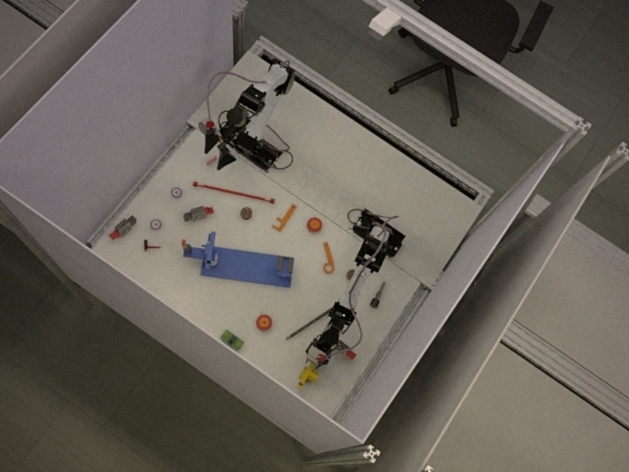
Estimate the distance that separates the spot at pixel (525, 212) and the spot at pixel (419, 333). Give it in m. roughly 1.06 m
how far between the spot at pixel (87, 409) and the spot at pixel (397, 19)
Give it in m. roughly 2.27 m
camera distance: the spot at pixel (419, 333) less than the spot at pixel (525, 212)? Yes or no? yes
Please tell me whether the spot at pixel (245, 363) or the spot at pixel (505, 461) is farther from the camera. the spot at pixel (505, 461)
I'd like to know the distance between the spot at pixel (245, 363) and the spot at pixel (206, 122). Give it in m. roughly 0.95 m
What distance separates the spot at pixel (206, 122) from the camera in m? roughly 2.46 m
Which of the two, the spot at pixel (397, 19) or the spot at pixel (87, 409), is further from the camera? the spot at pixel (87, 409)
